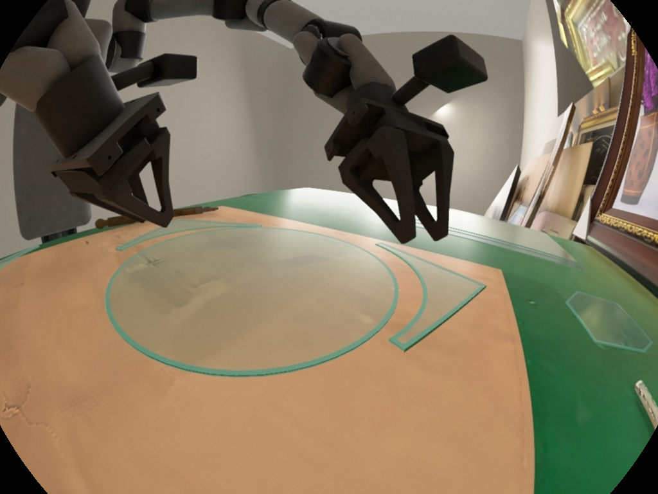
- Depth estimate for the spot at 181,63, please. Tell me briefly.
- Looks like 14.7 centimetres.
- Which is the more distant of the clear glass offcut @ 177,227 and the small clear hexagonal scrap @ 602,318? Tell me briefly.
- The clear glass offcut is the more distant one.
- Give the 3D distance separating the clear glass disc @ 320,292 and the small clear hexagonal scrap @ 602,318. Tell me briefly.
- It's about 21.5 centimetres.
- distance camera the spot at 229,219
Tell me briefly.
- Looks like 26.8 centimetres.
- depth check: the clear glass disc @ 320,292 beyond the spot at 301,20? (yes/no)
- no
